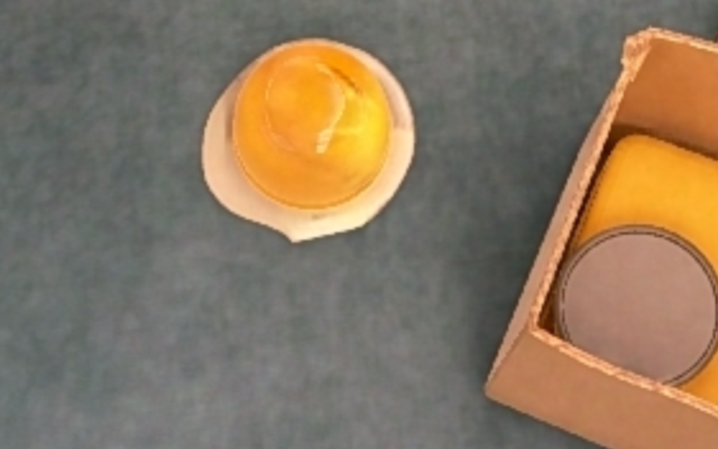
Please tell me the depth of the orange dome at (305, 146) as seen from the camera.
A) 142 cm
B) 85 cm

B

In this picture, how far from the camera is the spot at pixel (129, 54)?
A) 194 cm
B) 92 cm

B

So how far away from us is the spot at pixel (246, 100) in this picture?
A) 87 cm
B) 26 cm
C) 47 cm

A

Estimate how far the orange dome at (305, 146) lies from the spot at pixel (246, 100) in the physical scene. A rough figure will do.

4 cm

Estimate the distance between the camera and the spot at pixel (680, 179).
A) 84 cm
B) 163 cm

A

